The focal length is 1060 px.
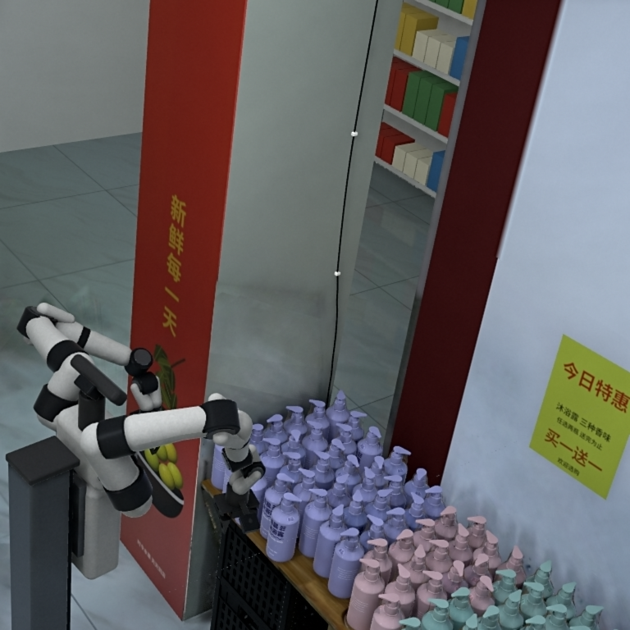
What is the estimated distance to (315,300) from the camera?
3.184m

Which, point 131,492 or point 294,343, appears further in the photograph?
point 294,343

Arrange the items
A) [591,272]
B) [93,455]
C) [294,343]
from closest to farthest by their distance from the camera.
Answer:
[93,455]
[591,272]
[294,343]

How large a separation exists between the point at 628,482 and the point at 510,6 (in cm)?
131.5

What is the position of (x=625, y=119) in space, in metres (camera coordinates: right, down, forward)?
(0.765, -0.482, 2.619)

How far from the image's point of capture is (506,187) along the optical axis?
2980mm

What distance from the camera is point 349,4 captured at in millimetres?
2699

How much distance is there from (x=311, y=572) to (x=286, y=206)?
1.035 meters

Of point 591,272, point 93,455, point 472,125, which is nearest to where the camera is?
point 93,455

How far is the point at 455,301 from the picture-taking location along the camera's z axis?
3.251 meters

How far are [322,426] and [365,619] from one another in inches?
25.27

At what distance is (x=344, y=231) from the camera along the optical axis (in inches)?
122.41

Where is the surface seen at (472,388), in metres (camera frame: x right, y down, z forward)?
(0.487, 0.227, 3.278)

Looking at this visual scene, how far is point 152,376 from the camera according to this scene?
281.5 centimetres

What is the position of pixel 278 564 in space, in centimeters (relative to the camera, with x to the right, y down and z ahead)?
(-10.4, 71.0, 302.1)

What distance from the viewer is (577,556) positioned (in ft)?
10.134

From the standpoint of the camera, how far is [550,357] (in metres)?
2.996

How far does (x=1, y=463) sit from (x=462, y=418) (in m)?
1.887

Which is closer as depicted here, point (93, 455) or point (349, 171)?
point (93, 455)

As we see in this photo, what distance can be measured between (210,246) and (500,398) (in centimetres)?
99.3

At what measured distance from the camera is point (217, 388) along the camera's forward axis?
3.124 metres

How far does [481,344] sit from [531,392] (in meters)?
0.219

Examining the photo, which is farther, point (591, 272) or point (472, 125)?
point (472, 125)
